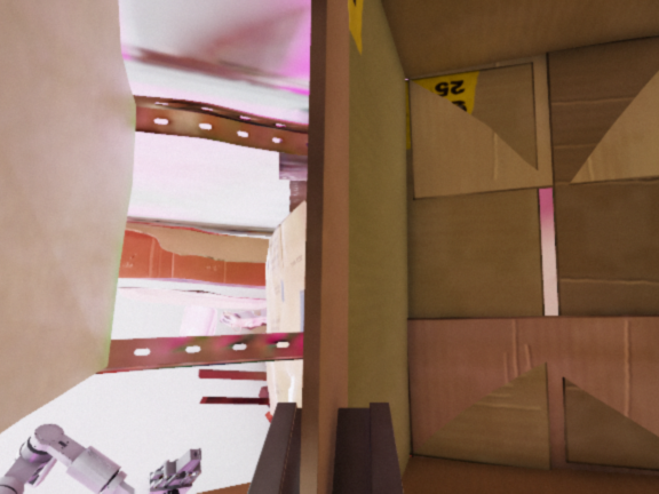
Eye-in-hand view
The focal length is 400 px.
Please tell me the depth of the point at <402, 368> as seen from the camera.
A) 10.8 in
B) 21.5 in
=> A
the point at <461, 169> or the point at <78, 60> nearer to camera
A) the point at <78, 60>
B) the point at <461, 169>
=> A
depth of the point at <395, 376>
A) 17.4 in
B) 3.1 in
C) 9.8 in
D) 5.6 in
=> C
